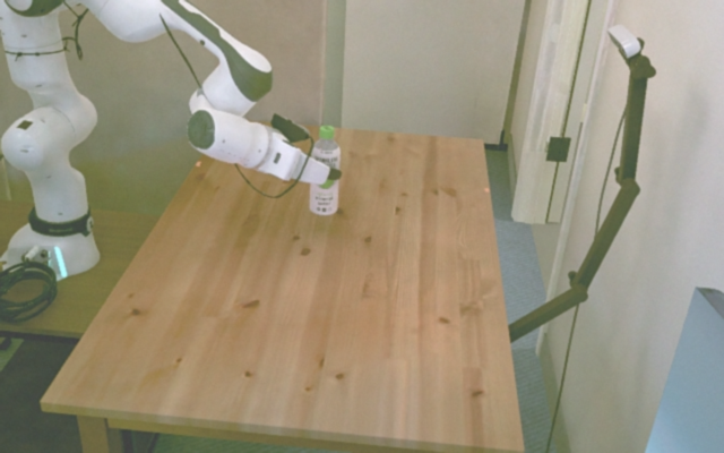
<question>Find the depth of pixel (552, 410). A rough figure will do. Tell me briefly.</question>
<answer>2.2 metres or so.</answer>
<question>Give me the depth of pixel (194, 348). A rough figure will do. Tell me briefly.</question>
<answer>1.3 metres.</answer>
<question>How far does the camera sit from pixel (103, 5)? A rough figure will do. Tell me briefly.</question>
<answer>Estimated at 1.4 metres.</answer>
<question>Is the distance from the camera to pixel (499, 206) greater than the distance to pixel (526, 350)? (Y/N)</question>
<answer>Y</answer>
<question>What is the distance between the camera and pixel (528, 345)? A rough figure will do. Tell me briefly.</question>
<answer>Pixel (528, 345) sits about 2.5 metres away.</answer>
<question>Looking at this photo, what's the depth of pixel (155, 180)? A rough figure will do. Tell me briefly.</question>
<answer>Pixel (155, 180) sits about 2.3 metres away.</answer>
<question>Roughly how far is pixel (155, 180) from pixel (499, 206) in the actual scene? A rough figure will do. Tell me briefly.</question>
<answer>They're about 1.6 metres apart.</answer>
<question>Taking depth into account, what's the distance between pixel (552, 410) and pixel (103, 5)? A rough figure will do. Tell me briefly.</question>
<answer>Around 1.6 metres, point to point.</answer>
